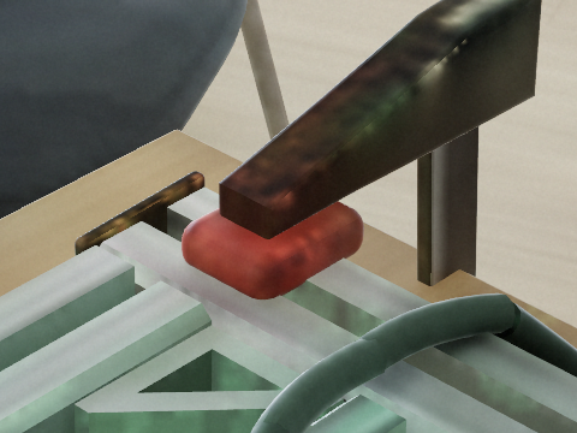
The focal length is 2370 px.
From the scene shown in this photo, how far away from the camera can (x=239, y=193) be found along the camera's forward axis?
502 mm

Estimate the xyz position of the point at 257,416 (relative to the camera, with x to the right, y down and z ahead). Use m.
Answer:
(-0.006, 0.040, 0.473)

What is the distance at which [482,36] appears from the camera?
0.534 m

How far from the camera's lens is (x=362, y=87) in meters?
0.522

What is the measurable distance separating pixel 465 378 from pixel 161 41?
730 mm

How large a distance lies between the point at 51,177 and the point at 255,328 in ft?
2.015

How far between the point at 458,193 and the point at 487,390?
3.72 inches

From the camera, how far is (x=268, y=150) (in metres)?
0.510

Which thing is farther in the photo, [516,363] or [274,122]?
[274,122]

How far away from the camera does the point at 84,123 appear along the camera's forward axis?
3.692ft

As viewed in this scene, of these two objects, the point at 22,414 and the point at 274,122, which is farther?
the point at 274,122

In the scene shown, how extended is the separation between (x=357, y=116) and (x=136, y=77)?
653 millimetres

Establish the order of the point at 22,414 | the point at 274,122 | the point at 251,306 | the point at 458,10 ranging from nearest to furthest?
the point at 22,414, the point at 251,306, the point at 458,10, the point at 274,122

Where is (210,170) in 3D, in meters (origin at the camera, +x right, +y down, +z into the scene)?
(-0.020, -0.012, 0.617)

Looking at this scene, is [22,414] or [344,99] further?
[344,99]

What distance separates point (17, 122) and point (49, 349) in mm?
660

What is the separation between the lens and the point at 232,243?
0.503 m

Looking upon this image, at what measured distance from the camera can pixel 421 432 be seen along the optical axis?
0.466 metres

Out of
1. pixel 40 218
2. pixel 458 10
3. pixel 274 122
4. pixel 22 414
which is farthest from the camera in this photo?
pixel 274 122

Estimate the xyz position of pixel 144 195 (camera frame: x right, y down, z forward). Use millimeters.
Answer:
(-37, -5, 606)

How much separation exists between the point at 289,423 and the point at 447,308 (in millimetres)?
64

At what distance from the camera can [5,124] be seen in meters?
1.133

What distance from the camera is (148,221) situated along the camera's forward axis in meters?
0.531
